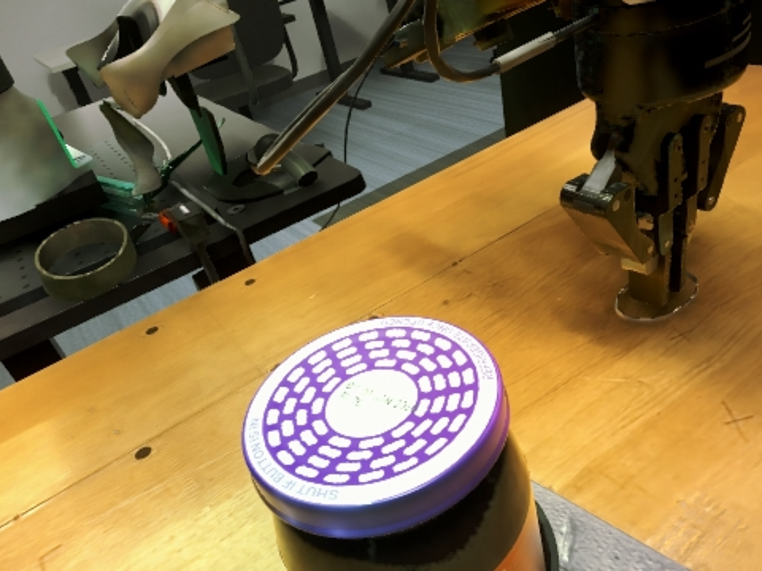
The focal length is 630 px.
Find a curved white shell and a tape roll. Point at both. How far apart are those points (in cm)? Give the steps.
Curved white shell: pixel (137, 62), depth ≈ 56.7 cm
Tape roll: pixel (91, 283), depth ≈ 56.1 cm
Offset in the image plane ≈ 20.2 cm
Depth offset = 56.7 - 56.1 = 0.6 cm
Straight-line distance = √(offset in the image plane² + depth offset²) = √(20.2² + 0.6²) = 20.2 cm
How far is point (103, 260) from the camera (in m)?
0.61
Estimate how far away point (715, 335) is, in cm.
34.2
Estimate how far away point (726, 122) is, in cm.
33.7
